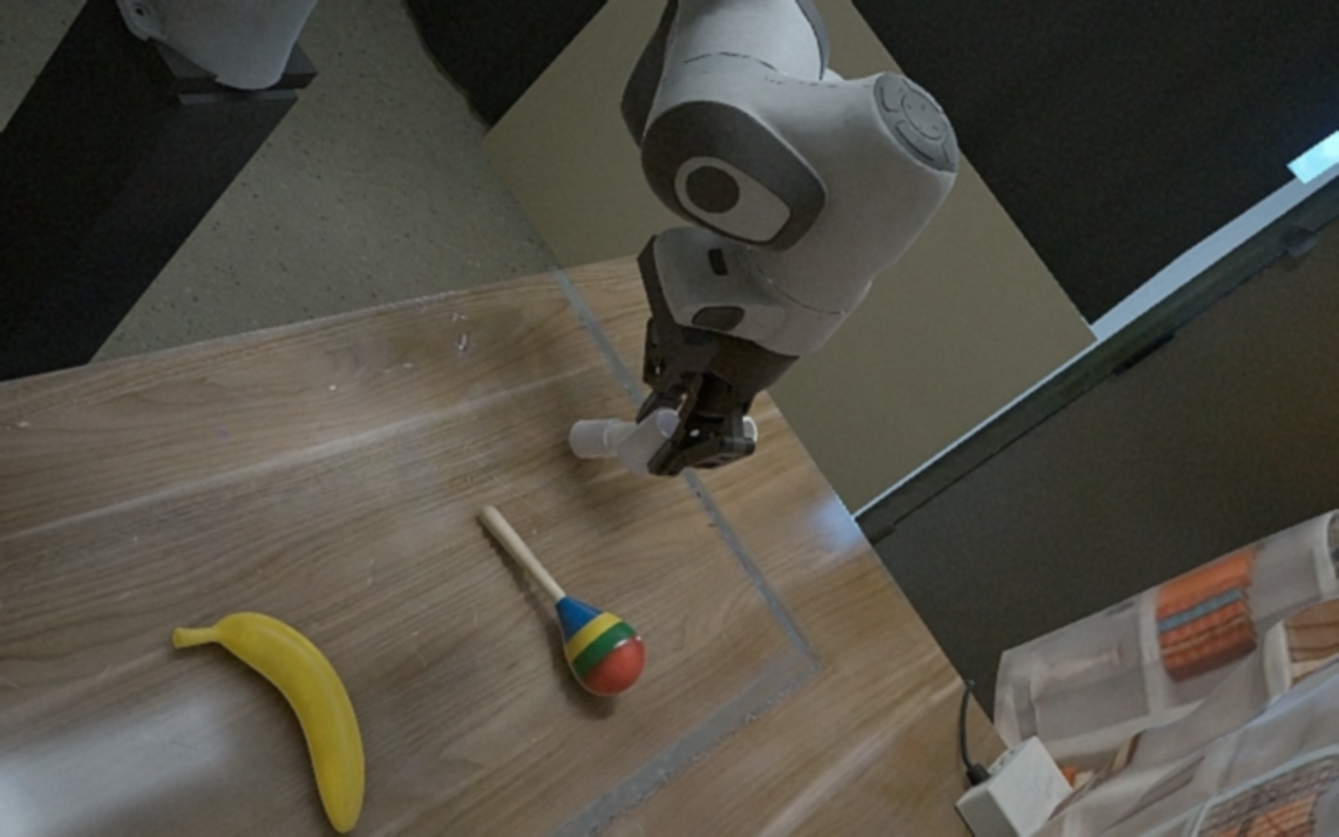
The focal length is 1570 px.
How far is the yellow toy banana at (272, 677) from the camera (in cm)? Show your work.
Real size ~ 14.4 cm
Endpoints: (221, 619), (364, 781)
Size in pixels = sqrt((364 - 221)**2 + (781 - 619)**2) = 216 px
Distance from the camera = focal length * real size / size in pixels = 1570 * 14.4 / 216 = 104.7 cm
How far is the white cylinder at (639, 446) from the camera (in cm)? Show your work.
Real size ~ 5.3 cm
Endpoints: (626, 468), (665, 406)
Size in pixels = sqrt((665 - 626)**2 + (468 - 406)**2) = 73 px
Distance from the camera = focal length * real size / size in pixels = 1570 * 5.3 / 73 = 114.0 cm
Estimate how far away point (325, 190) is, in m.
2.847
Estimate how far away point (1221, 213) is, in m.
2.549
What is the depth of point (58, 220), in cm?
147.2
